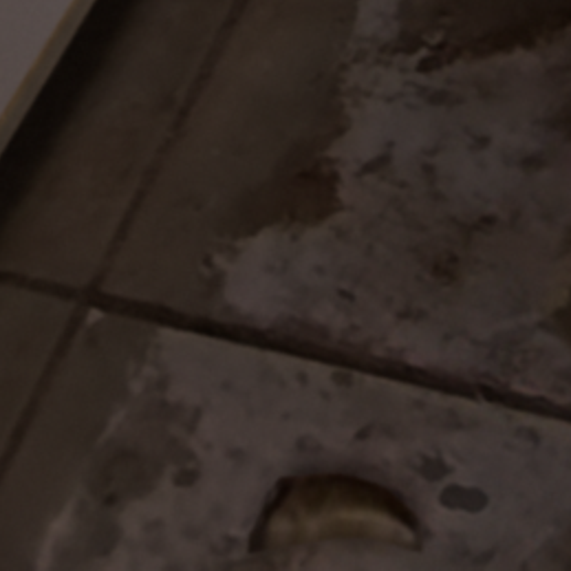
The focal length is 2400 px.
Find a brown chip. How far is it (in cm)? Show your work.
Position in the image: (334, 505)
Endpoints: (260, 513), (416, 513)
Apparent size = 416 − 260 = 156 px
Actual size ≈ 6.0 cm
Depth = focal length × actual size / apparent size = 2400 × 6.0 / 156 = 92.3 cm
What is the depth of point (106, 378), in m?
0.990
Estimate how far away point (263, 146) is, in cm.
105.9
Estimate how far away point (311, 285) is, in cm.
100.2
